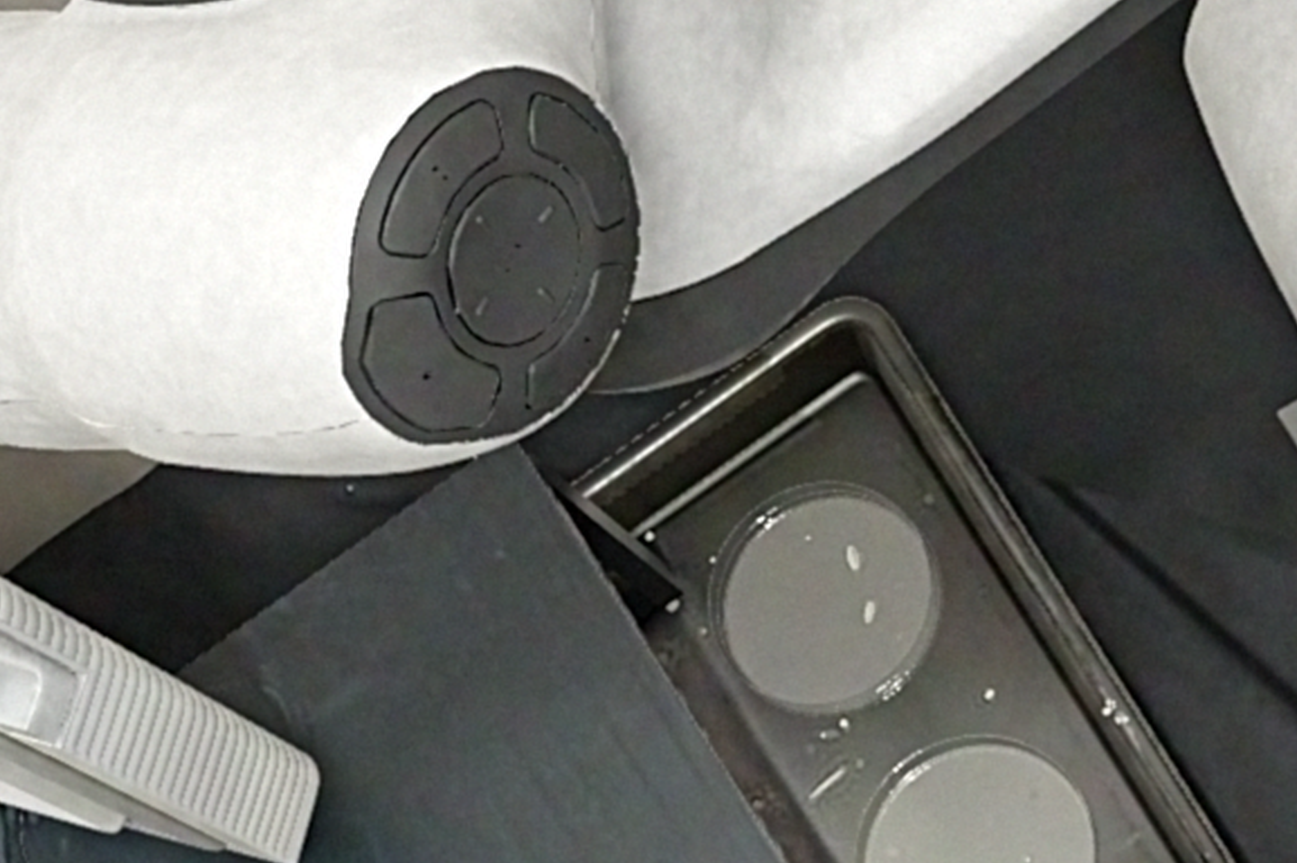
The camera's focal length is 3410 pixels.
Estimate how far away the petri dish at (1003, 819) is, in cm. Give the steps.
Physical span: about 9.5 cm
Opposite edges: (851, 858), (1098, 858)
Span in the image = 1098 - 851 = 247 px
Depth = focal length * physical span / span in the image = 3410 * 9.5 / 247 = 131.2 cm
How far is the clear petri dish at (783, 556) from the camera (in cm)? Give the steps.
Physical span: about 9.1 cm
Opposite edges: (744, 680), (907, 517)
Span in the image = sqrt((907 - 744)^2 + (680 - 517)^2) = 231 px
Depth = focal length * physical span / span in the image = 3410 * 9.1 / 231 = 134.3 cm
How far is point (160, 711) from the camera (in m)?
1.054
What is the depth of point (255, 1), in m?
0.634
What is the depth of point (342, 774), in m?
1.217
